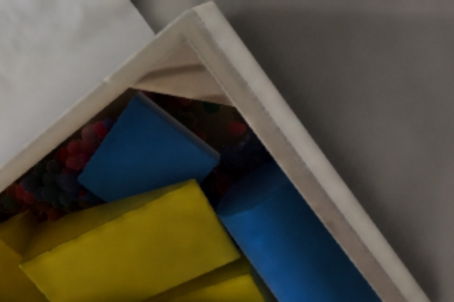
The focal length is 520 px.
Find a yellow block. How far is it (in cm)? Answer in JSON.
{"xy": [100, 264], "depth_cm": 15.5}
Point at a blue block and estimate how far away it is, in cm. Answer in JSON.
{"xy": [152, 144], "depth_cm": 14.7}
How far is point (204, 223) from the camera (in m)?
0.149
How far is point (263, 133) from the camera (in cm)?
10.4
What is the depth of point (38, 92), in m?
0.171
